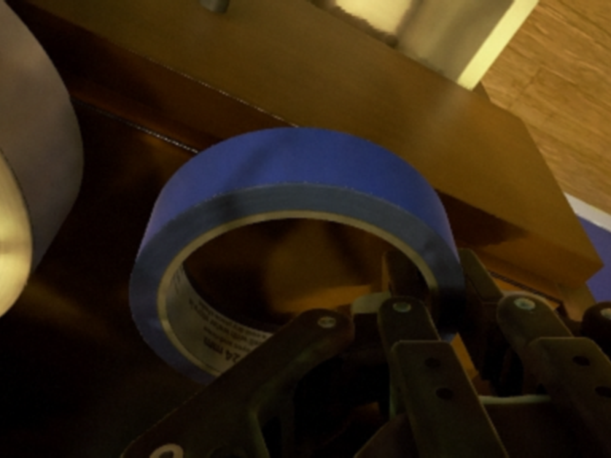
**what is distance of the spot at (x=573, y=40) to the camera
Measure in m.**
about 1.207 meters

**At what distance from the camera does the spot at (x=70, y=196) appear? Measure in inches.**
about 6.3 inches

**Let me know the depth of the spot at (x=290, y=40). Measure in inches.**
about 8.3 inches

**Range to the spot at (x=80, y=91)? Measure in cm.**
about 15.3 centimeters

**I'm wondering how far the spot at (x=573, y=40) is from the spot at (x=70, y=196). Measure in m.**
about 1.336 meters

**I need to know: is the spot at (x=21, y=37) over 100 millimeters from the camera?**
yes

